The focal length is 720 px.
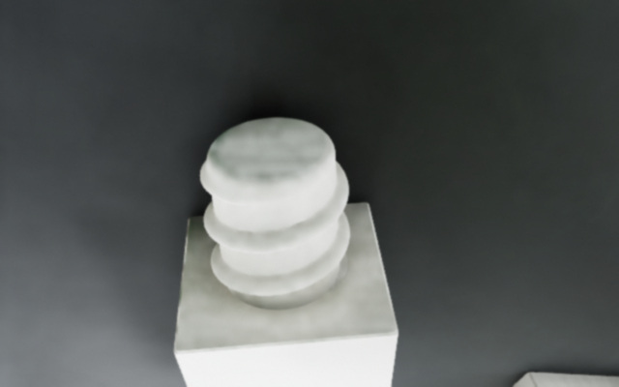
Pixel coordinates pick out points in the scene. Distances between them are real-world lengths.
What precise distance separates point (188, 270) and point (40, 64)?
0.041 meters

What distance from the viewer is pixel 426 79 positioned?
4.51 inches

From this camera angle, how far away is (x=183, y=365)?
11.2 centimetres

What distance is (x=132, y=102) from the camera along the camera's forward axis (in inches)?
4.45

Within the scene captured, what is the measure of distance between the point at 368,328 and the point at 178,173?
4.4cm

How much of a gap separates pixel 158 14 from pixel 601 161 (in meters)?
0.085

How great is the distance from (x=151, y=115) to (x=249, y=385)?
0.047 m

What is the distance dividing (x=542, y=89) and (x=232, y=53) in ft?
0.168

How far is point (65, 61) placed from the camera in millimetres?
106

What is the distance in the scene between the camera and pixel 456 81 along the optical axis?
0.379 feet

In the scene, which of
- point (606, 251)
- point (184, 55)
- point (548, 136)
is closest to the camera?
point (184, 55)

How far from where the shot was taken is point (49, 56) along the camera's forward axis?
0.344ft

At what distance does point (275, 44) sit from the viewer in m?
0.107

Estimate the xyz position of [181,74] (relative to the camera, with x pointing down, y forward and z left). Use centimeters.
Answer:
(-1.8, 10.9, 2.0)

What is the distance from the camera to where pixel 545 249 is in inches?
6.15

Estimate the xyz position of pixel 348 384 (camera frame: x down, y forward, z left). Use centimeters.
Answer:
(3.3, 12.3, -0.7)

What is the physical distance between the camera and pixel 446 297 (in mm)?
169

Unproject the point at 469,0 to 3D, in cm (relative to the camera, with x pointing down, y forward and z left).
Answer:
(-2.8, 10.3, -2.3)

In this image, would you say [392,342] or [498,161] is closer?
[392,342]

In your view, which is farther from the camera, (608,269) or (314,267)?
(608,269)

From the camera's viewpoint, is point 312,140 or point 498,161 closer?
point 312,140

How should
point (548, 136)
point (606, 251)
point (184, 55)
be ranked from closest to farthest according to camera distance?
point (184, 55), point (548, 136), point (606, 251)

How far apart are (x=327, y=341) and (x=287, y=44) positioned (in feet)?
0.148
